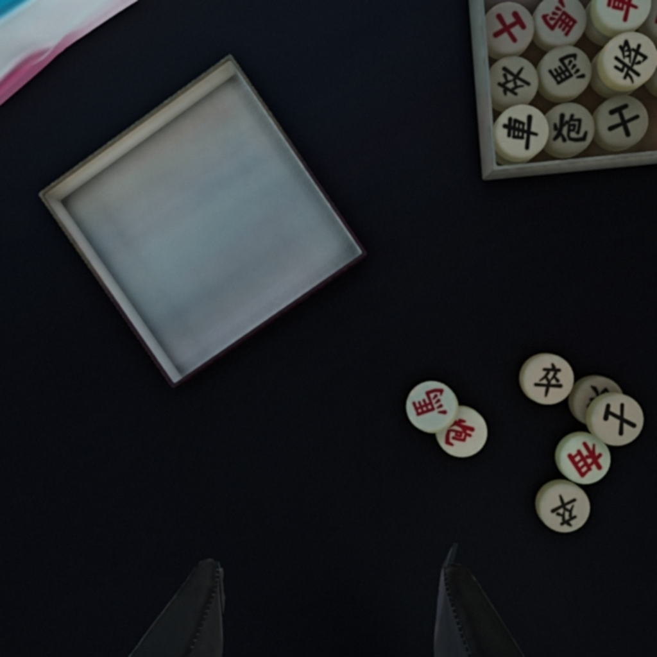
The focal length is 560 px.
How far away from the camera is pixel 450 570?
0.300ft

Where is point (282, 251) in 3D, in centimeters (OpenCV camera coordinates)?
(-2.5, -4.2, 30.4)

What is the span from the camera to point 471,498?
30.7 centimetres

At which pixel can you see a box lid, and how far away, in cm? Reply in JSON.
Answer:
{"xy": [208, 160], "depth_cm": 30.3}

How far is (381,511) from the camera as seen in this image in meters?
0.31

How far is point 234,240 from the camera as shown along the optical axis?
0.30 m

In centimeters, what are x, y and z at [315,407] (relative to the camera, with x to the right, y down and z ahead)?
(-0.7, 4.3, 30.9)

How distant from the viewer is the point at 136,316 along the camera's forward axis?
0.30 m

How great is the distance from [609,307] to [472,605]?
259 millimetres

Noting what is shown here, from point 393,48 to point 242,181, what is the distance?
0.354 ft

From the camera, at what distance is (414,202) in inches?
11.90

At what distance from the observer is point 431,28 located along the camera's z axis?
0.979 ft

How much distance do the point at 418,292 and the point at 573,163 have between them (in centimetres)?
9.9

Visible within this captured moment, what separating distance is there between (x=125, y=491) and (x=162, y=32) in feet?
0.83

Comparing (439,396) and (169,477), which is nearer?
(439,396)

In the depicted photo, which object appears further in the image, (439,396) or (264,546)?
(264,546)

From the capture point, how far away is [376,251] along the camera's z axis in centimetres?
30.4
